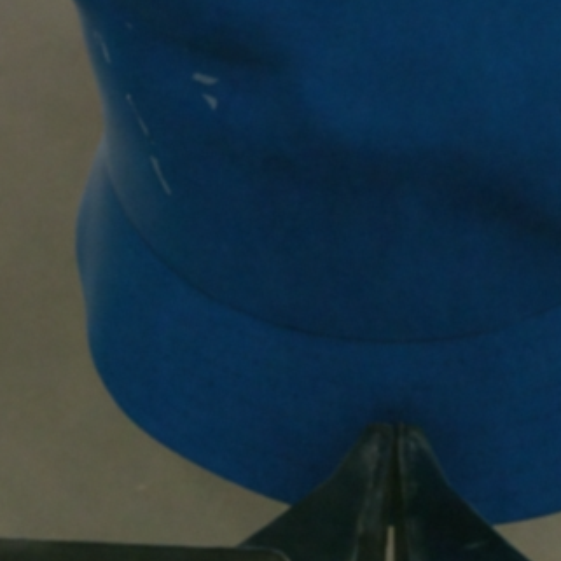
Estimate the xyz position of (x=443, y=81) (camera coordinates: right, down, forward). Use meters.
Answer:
(0.025, -0.031, 0.097)

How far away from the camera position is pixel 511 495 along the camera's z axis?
139mm

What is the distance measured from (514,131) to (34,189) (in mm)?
403

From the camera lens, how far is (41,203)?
44.1 cm

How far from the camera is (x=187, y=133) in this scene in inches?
4.87

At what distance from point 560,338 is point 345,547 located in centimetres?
8.0

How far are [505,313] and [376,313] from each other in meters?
0.03

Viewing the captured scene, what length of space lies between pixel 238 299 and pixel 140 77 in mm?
49

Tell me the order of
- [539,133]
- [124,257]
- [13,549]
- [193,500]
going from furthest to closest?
[193,500] → [124,257] → [539,133] → [13,549]

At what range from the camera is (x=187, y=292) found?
0.16m

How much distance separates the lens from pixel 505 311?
0.417ft

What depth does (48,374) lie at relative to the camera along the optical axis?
36.7 centimetres

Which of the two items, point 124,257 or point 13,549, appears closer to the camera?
point 13,549

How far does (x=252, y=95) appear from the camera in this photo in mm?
109

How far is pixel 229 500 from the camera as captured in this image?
311mm

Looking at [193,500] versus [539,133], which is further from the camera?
[193,500]

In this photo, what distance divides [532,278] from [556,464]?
4.6 centimetres

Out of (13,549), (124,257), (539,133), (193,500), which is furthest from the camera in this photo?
(193,500)

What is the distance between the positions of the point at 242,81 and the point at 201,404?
8.4cm

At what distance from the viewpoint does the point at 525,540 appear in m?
0.28

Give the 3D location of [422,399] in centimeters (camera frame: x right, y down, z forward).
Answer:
(3.1, 2.6, 13.6)

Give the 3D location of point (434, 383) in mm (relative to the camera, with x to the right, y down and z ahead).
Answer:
(33, 22, 134)
